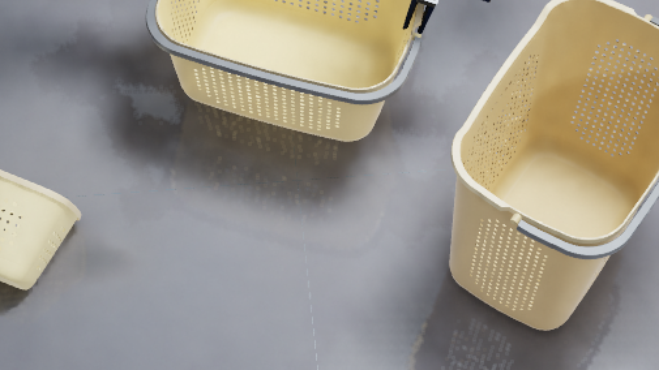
Query: Find the depth of the large cream basket at (580,214). (Unit: meters) Answer in a sentence.
Result: The scene depth at the large cream basket at (580,214) is 2.31 m.
Query: Tell me the distance from the camera to point (65,46). (Unit: meters) Tell me briefly.
Result: Point (65,46) sits 2.41 m from the camera.
Query: For this image, determine the depth of point (238,368). (Unit: meters) Tell me briefly.
Result: Point (238,368) has a depth from the camera of 2.19 m.
Query: please estimate depth for point (337,278)
(Unit: meters) Answer in a sentence.
Result: The distance between the camera and point (337,278) comes out to 2.25 m.
